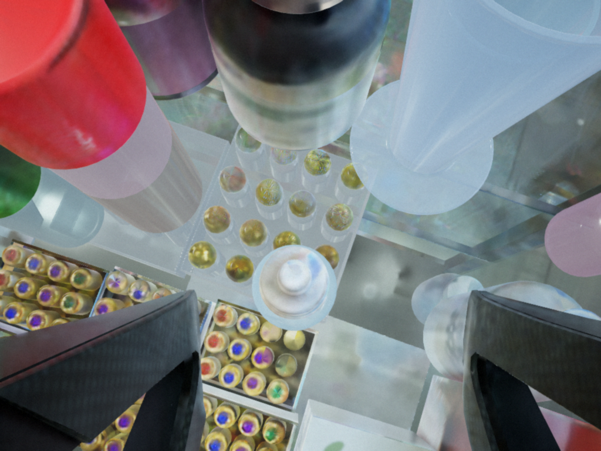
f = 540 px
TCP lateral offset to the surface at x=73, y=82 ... Left: 4.4 cm
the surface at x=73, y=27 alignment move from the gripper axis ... Left: 4.1 cm, up: 5.0 cm
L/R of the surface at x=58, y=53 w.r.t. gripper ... Left
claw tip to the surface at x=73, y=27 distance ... 6.5 cm
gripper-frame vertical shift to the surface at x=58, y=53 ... Up: 4.6 cm
